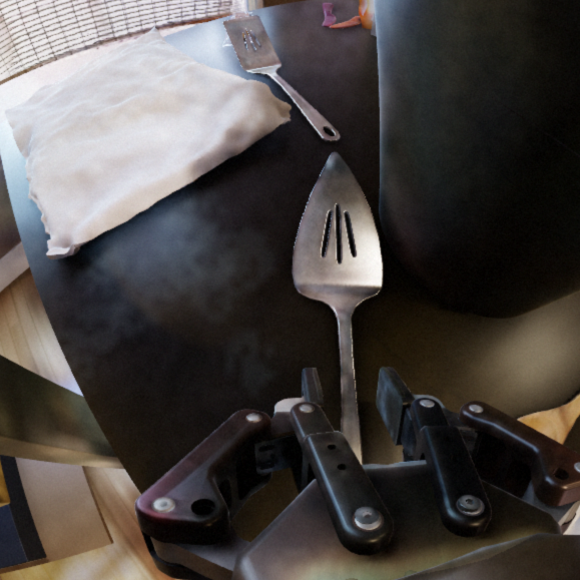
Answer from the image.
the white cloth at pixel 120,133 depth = 31.1 cm
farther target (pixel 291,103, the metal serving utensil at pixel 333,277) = Pixel 291,103
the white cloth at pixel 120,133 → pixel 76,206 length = 10.2 cm
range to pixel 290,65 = 40.3 cm
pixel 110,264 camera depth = 24.5 cm
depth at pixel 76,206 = 26.2 cm
